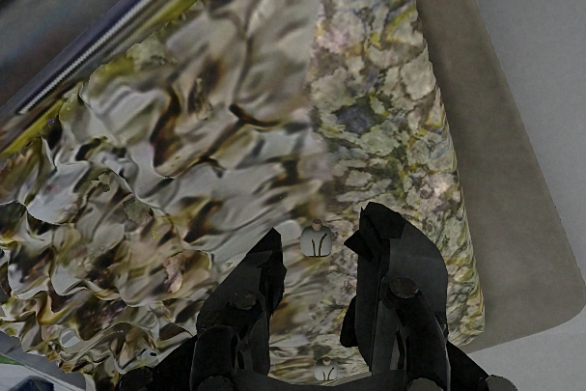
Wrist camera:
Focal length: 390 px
- remaining end effector advance to the large grey tray at pixel x=495, y=190 (centimetres)?
- The large grey tray at pixel x=495, y=190: 2.2 cm.
- If we only count the gripper's forward direction, how far is the spot at x=292, y=307 from the fingertips (centimetres)?
- 1.9 cm.
- hand lined up w/ the large grey tray at pixel x=495, y=190 to within 4 cm?
- no
- Does the direction the gripper faces take it within 4 cm of the spot at x=292, y=307?
- no
- Along the gripper's pointing direction, would the spot at x=310, y=191 lie beyond a 2 cm advance?
- no
